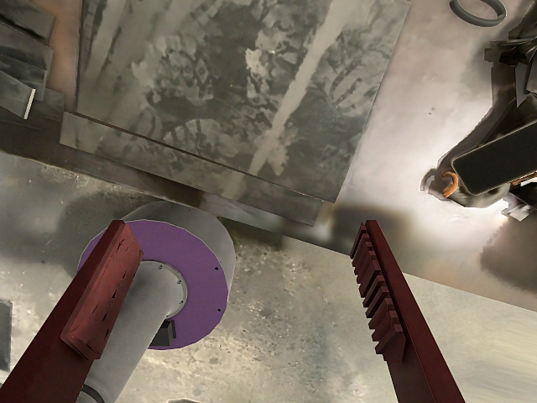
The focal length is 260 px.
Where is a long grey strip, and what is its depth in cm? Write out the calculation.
Position in the image: (294, 179)
Endpoints: (75, 95), (339, 192)
Apparent size = √((339 - 75)² + (192 - 95)²) = 281 px
True size ≈ 49.0 cm
Distance from the camera = focal length × true size / apparent size = 260 × 49.0 / 281 = 45.3 cm
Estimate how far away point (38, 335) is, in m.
0.072
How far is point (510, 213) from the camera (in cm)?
49.8
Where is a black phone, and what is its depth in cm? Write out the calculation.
Position in the image: (514, 149)
Endpoints: (493, 141), (511, 181)
Apparent size = √((511 - 493)² + (181 - 141)²) = 44 px
True size ≈ 7.3 cm
Distance from the camera = focal length × true size / apparent size = 260 × 7.3 / 44 = 43.1 cm
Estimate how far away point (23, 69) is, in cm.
42.1
